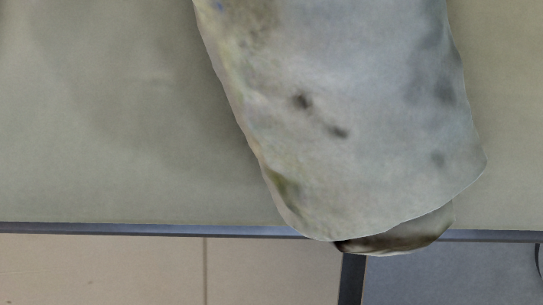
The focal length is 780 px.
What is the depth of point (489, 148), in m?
0.178
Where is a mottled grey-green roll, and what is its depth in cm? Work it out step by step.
Pixel: (317, 37)
Edge pixels: (240, 127), (454, 44)
Apparent span = √((454 - 240)² + (127 - 44)²) = 230 px
Real span ≈ 3.9 cm
Depth = focal length × real span / apparent span = 780 × 3.9 / 230 = 13.2 cm
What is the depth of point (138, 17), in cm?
16.2
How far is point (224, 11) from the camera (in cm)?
12.2
